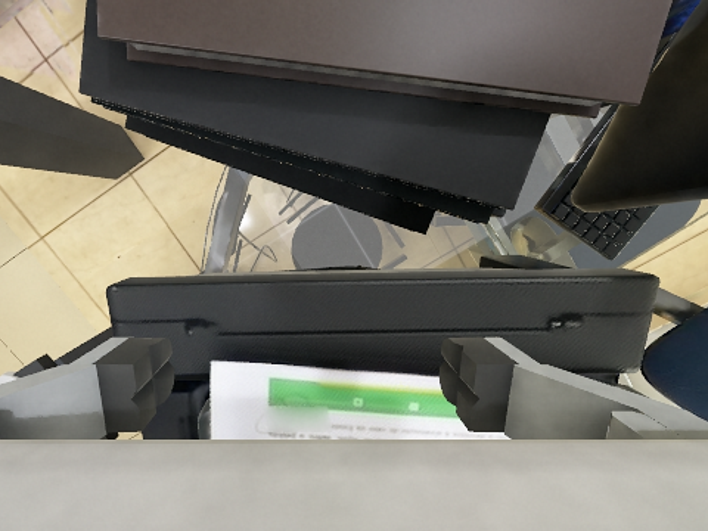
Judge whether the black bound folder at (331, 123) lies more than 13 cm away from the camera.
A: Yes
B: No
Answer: A: Yes
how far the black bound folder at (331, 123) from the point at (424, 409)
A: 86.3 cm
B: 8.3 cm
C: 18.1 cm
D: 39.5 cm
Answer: C: 18.1 cm
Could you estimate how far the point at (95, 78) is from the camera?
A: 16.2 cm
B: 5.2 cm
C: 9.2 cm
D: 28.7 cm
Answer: A: 16.2 cm
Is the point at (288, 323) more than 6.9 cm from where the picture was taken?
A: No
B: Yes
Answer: B: Yes
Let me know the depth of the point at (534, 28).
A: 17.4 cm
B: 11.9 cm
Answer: A: 17.4 cm
